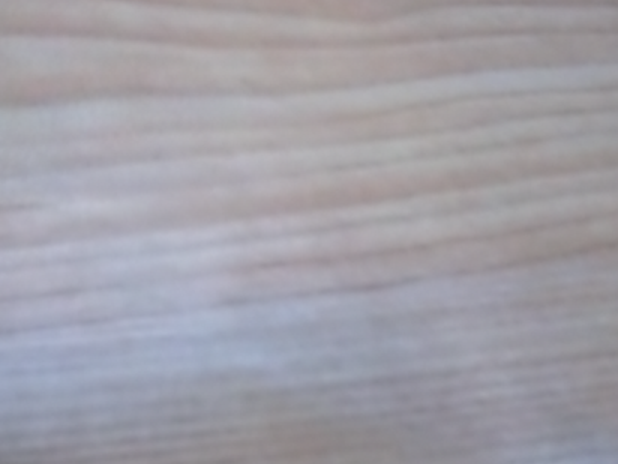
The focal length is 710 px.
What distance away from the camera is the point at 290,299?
11.2 centimetres

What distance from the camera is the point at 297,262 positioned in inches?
4.62

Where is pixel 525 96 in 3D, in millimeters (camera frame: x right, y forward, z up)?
(46, 169, 30)

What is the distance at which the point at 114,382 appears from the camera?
93 millimetres

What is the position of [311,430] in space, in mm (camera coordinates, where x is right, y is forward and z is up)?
(0, 100, -28)

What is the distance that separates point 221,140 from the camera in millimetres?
128

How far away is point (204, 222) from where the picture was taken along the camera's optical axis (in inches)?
4.53

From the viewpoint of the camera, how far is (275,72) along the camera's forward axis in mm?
144

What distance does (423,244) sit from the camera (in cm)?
13.0

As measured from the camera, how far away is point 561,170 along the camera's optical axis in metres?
0.157

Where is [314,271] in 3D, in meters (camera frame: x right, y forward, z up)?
(0.000, 0.118, -0.006)

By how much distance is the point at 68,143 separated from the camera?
4.51 inches
